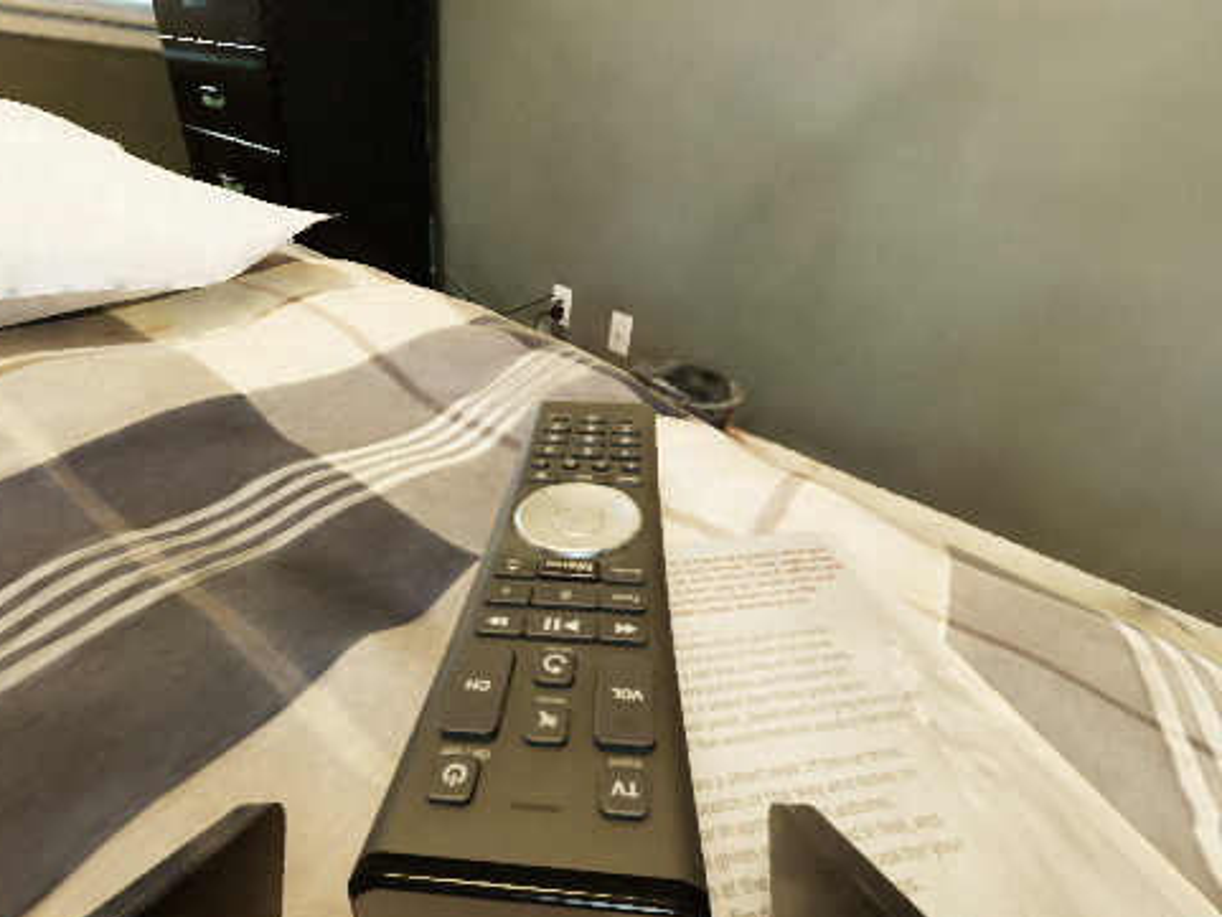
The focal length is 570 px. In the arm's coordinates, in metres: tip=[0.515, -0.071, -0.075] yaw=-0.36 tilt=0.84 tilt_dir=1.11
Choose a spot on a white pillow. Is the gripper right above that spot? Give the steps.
White pillow: pixel (11, 194)
Where the gripper would land: (524, 878)
Offset right in the image ~ -0.296 m
Offset up in the image ~ 0.299 m
Image right, in the arm's axes = (cos(yaw), sin(yaw)) = (cos(-0.36), sin(-0.36)) = (0.936, -0.352)
Image up, in the arm's axes = (-sin(yaw), cos(yaw)) = (0.352, 0.936)
Move = offset right * image right + offset up * image up = -0.296 * (0.936, -0.352) + 0.299 * (0.352, 0.936) = (-0.172, 0.384) m
Target = tip + move = (0.515, -0.071) + (-0.172, 0.384) = (0.343, 0.313) m
Distance to move = sqrt((-0.172)**2 + 0.384**2) = 0.421 m
Lined up (within 0.02 m)? 0.421 >= 0.02, so no
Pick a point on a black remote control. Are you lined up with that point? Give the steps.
Black remote control: pixel (537, 674)
Where the gripper would land: (524, 878)
Offset right in the image ~ -0.001 m
Offset up in the image ~ 0.025 m
Image right, in the arm's axes = (cos(yaw), sin(yaw)) = (cos(-0.36), sin(-0.36)) = (0.936, -0.352)
Image up, in the arm's axes = (-sin(yaw), cos(yaw)) = (0.352, 0.936)
Move = offset right * image right + offset up * image up = -0.001 * (0.936, -0.352) + 0.025 * (0.352, 0.936) = (0.008, 0.024) m
Target = tip + move = (0.515, -0.071) + (0.008, 0.024) = (0.523, -0.047) m
Distance to move = sqrt(0.008**2 + 0.024**2) = 0.025 m
Lined up (within 0.02 m)? 0.025 >= 0.02, so no
